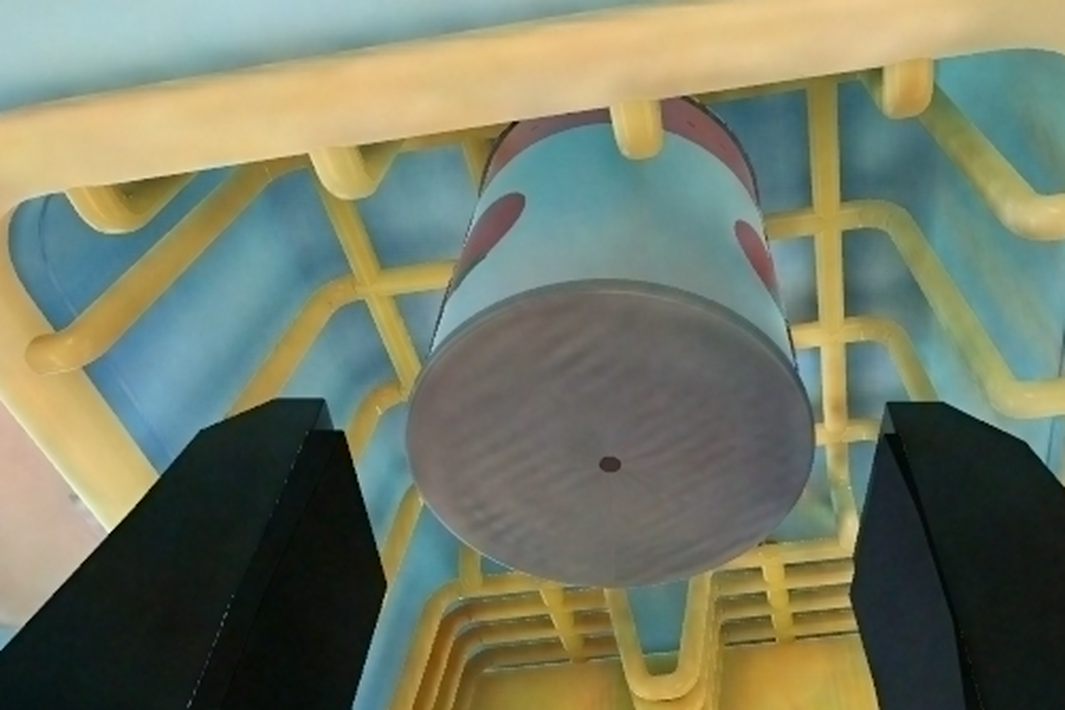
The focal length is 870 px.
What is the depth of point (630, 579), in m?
0.109
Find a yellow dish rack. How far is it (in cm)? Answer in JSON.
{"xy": [900, 24], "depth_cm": 7.5}
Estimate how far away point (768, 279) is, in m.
0.104
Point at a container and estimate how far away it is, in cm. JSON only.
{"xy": [575, 413], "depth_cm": 9.2}
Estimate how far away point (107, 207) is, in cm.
8.6
